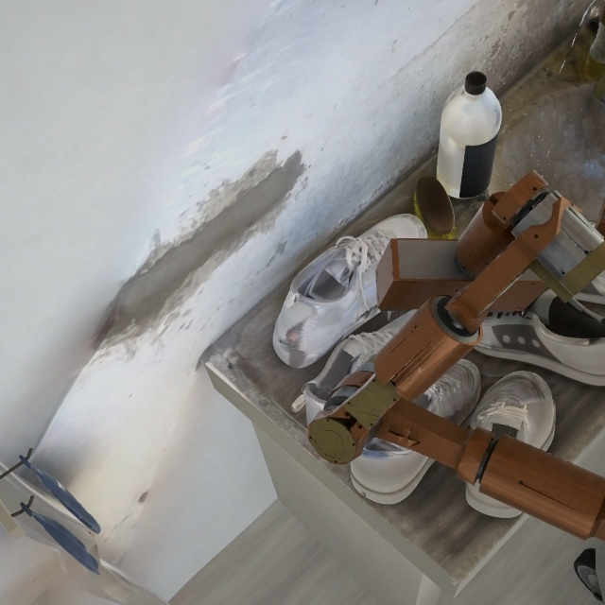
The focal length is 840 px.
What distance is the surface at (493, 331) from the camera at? 1.31 m
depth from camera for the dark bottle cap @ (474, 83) 1.25 m
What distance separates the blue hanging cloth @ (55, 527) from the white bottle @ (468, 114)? 0.83 m
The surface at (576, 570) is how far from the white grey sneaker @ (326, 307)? 1.08 m
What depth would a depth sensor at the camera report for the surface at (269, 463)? 1.82 m
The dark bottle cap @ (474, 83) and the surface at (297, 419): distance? 0.59 m
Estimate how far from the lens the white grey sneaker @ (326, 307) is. 1.23 m
